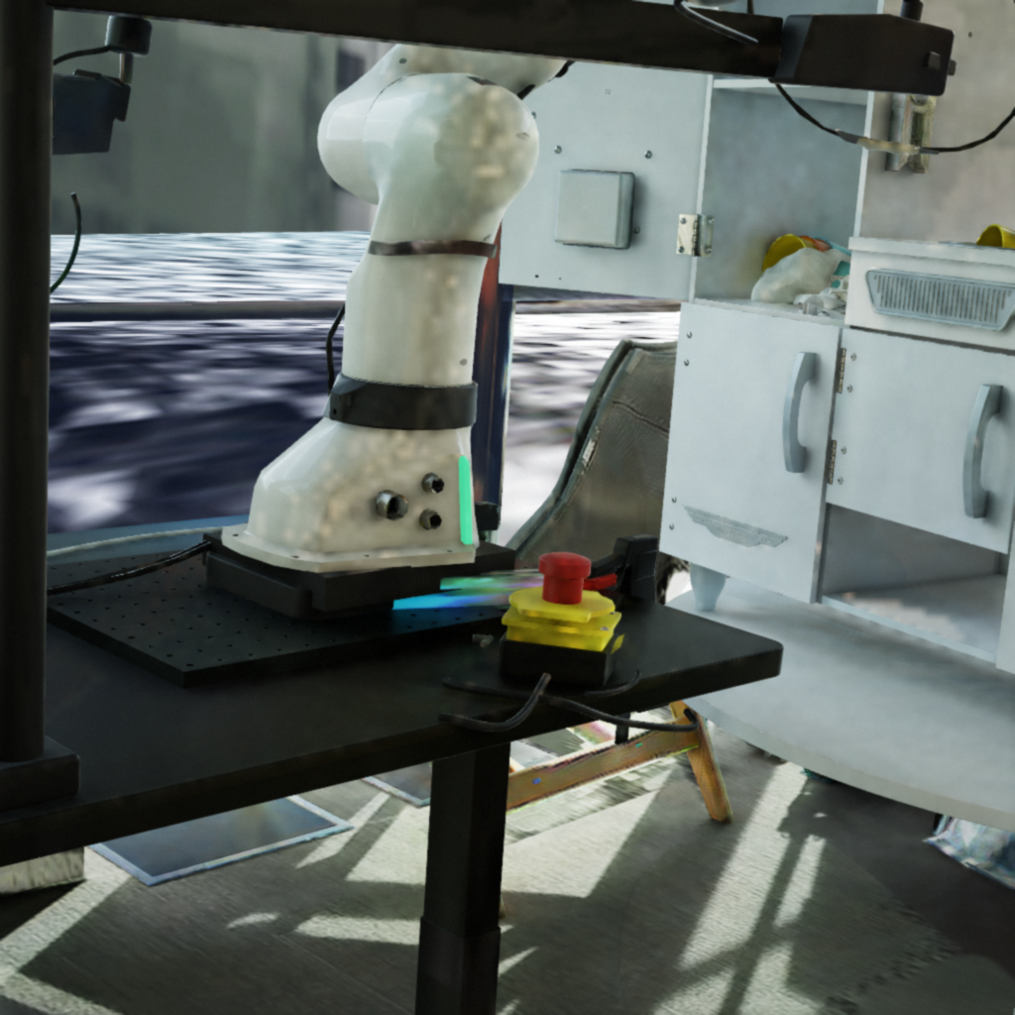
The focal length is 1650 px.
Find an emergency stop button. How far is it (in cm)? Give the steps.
Position in the image: (576, 644)
Edges: (555, 680), (572, 553)
Size in pixels = sqrt((572 - 555)^2 + (680 - 553)^2) = 128 px
True size: about 9.6 cm
Depth = focal length * true size / size in pixels = 1650 * 9.6 / 128 = 123.8 cm
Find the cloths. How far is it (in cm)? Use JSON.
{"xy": [796, 271], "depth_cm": 186.3}
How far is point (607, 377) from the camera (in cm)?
260.2
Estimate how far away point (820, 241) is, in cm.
193.6
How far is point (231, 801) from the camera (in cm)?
99.8
